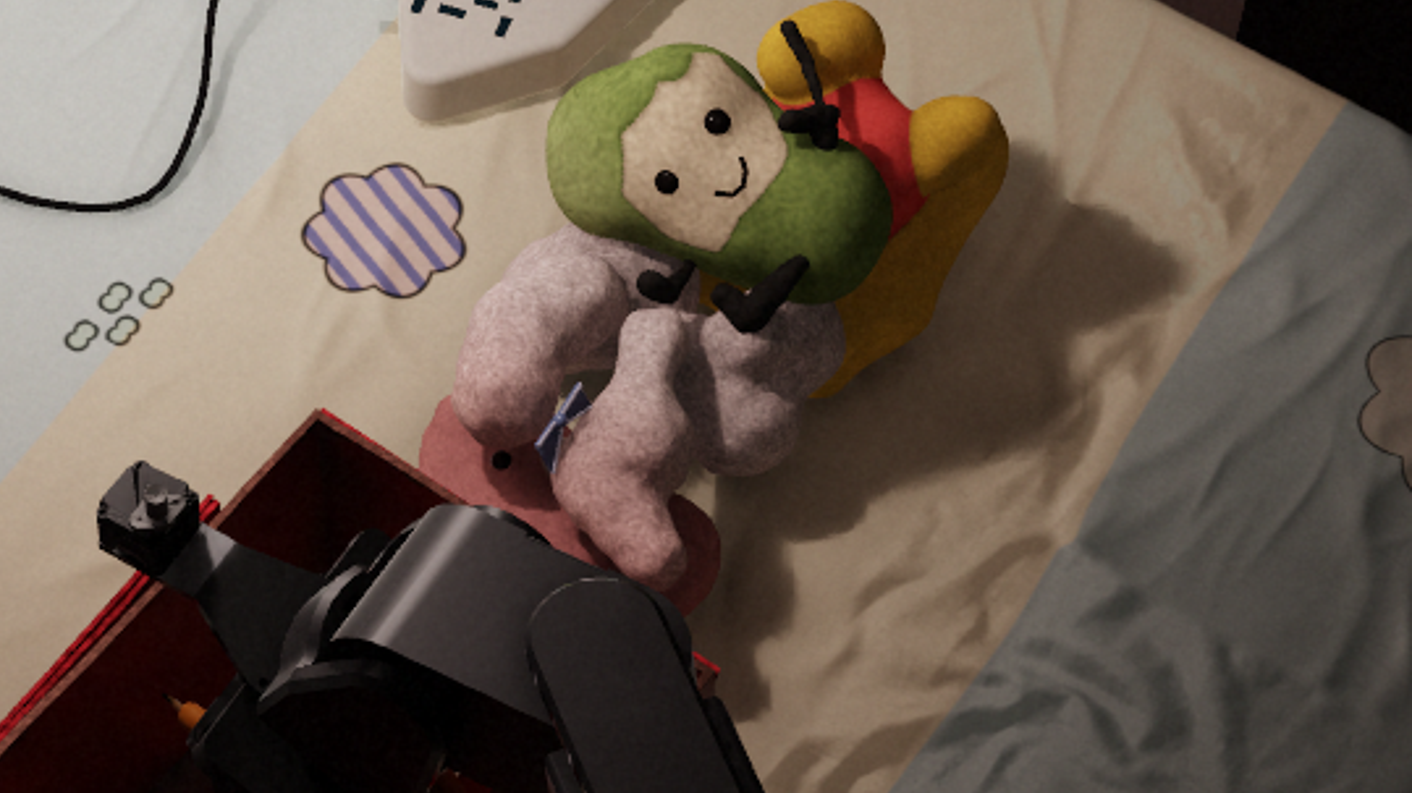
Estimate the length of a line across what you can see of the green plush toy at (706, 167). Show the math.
Physical size ≈ 10.8 cm
Edges: (644, 55), (783, 304)
Size in pixels = sqrt((783 - 644)^2 + (304 - 55)^2) = 285 px
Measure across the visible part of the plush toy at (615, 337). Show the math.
Physical size ≈ 13.1 cm
Edges: (520, 254), (766, 470)
Size in pixels = sqrt((766 - 520)^2 + (470 - 254)^2) = 327 px
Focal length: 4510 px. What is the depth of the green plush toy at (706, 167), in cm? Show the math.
Depth = focal length * physical size / size in pixels = 4510 * 10.8 / 285 = 170.9 cm
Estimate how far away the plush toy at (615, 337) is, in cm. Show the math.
Depth = focal length * physical size / size in pixels = 4510 * 13.1 / 327 = 180.7 cm
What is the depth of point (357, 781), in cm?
142.9
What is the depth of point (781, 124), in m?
1.666
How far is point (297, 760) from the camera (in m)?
1.459
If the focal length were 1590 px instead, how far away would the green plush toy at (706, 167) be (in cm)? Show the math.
Depth = focal length * physical size / size in pixels = 1590 * 10.8 / 285 = 60.3 cm
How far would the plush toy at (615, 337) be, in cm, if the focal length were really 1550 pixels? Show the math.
Depth = focal length * physical size / size in pixels = 1550 * 13.1 / 327 = 62.1 cm
